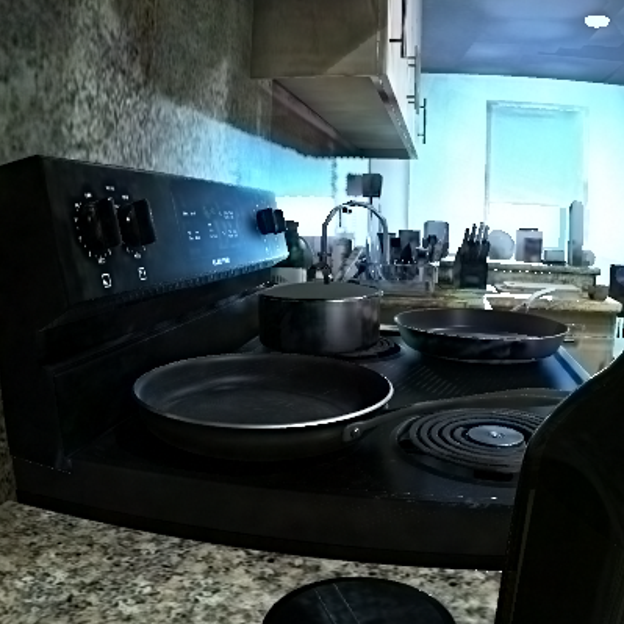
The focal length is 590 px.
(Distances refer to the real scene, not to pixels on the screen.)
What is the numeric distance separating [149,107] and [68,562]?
61.7 centimetres

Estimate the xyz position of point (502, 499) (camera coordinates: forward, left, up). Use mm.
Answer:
(445, -153, -152)

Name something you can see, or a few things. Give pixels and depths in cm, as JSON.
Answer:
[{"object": "metal pot", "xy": [304, 327], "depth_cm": 93.6}, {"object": "black frying pan", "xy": [297, 416], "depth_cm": 63.7}]

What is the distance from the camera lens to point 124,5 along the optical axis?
2.268 feet

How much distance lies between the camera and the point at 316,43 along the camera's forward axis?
45.65 inches

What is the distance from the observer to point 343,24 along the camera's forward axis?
1.142m

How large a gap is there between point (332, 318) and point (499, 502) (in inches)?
20.70

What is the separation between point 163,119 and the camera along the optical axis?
84.6cm

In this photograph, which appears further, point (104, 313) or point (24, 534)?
point (104, 313)

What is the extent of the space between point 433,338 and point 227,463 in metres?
0.474

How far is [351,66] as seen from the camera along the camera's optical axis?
3.780 ft

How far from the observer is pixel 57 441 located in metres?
0.512

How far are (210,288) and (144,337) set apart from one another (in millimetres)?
247

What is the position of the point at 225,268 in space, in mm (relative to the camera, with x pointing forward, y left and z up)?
(868, 127, 64)

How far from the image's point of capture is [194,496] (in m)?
0.490

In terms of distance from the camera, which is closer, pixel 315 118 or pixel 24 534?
pixel 24 534

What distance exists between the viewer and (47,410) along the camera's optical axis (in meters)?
0.510

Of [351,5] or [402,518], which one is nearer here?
[402,518]
